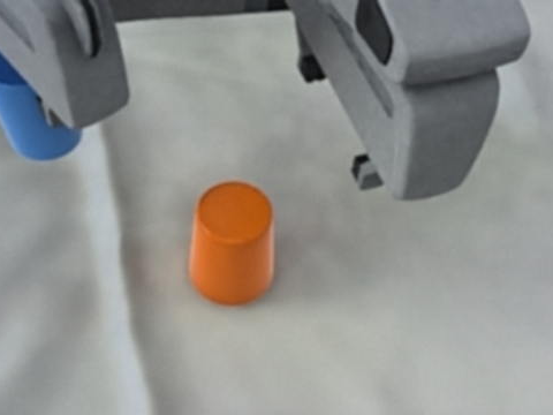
[request] Tell me: the orange cup at 226,229 or the surface at 545,48, which is nearer the camera?
[reply] the orange cup at 226,229
[request] What's the depth of the surface at 264,96 in this frame (cm)? Round it.
[reply] 66cm
[request] Checking: how far is the surface at 66,160 from my camera right now (cm)? Round it.
[reply] 60cm
[request] How far away from the viewer does the surface at 195,2 sit (cm)? Round it.
[reply] 183cm
[request] Looking at this photo, is the surface at 453,32 farther from the camera than the surface at 401,221? Yes or no?
[reply] no
[request] How far does the orange cup at 226,229 sit from the surface at 264,96 (cm)? Round it.
[reply] 22cm
[request] Quick one: depth of the surface at 111,259 (cm)? Round it.
[reply] 54cm
